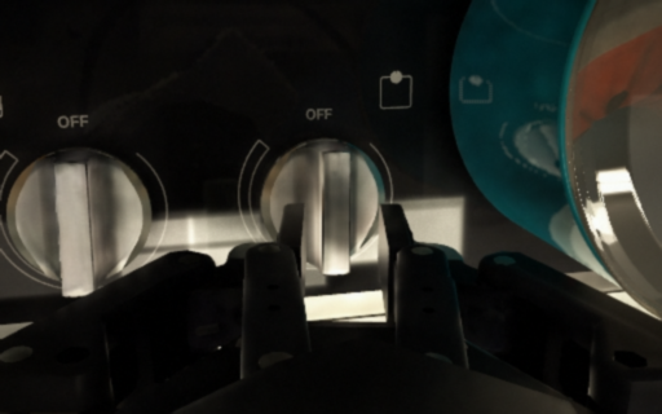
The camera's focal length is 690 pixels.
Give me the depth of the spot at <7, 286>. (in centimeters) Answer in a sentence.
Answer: The depth of the spot at <7, 286> is 21.2 centimeters.
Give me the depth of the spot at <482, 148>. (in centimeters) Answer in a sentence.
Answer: The depth of the spot at <482, 148> is 20.1 centimeters.
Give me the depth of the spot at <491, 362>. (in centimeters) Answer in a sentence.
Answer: The depth of the spot at <491, 362> is 12.6 centimeters.
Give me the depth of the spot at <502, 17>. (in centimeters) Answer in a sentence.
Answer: The depth of the spot at <502, 17> is 18.7 centimeters.
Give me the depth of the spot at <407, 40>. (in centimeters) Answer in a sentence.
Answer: The depth of the spot at <407, 40> is 22.4 centimeters.
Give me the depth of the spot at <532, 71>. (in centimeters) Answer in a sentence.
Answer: The depth of the spot at <532, 71> is 16.5 centimeters.
